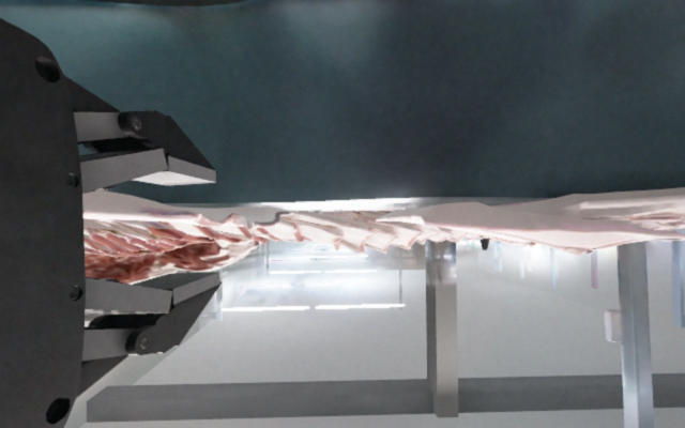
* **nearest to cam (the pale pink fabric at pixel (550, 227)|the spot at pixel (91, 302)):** spot at pixel (91, 302)
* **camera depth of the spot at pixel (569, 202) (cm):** 23.3
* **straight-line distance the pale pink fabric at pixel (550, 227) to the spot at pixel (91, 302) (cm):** 27.0
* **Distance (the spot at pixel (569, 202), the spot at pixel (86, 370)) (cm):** 29.6
